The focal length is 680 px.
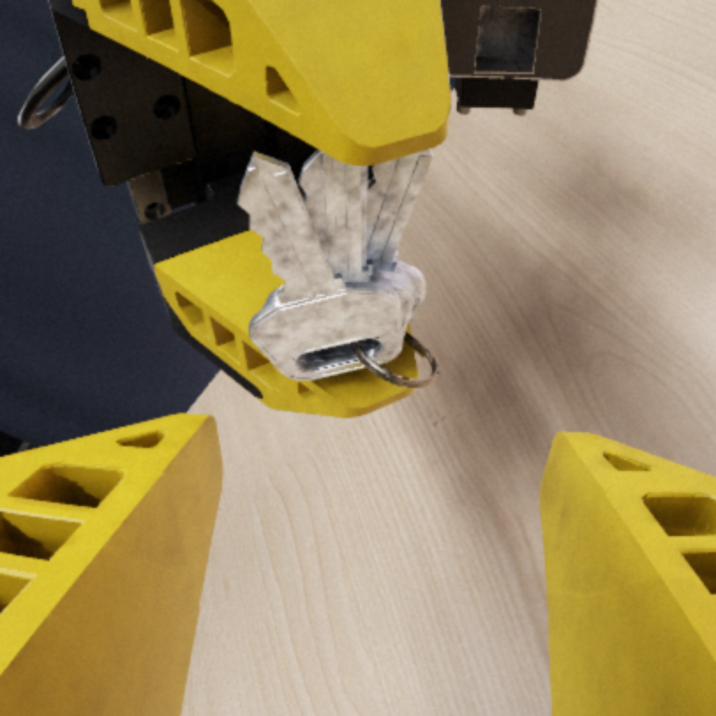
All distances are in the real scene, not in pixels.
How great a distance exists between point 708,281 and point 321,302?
159 mm

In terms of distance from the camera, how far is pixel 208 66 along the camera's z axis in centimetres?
8.6

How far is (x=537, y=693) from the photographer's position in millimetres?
190

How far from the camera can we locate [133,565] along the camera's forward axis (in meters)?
0.068

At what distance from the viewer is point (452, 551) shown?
0.798 feet

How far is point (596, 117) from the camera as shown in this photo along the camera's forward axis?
0.279 m

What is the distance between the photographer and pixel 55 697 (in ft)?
0.163

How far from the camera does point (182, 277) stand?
147 mm

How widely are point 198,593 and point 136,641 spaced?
2.5cm

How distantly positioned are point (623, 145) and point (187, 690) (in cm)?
34.0

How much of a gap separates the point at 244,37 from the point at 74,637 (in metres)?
0.070

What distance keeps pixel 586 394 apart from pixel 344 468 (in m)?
0.126

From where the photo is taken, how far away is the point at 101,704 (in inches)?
2.33

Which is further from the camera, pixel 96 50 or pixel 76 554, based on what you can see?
pixel 96 50

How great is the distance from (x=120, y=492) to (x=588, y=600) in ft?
0.185

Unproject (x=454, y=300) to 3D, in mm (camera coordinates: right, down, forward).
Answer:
(43, -26, 303)

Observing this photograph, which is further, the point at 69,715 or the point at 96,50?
the point at 96,50

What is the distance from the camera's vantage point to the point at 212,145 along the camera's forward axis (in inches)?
6.36

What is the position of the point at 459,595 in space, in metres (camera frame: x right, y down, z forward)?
(0.036, 0.084, 0.231)

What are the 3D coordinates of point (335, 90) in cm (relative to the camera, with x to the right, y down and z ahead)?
(-0.2, -3.1, 7.6)
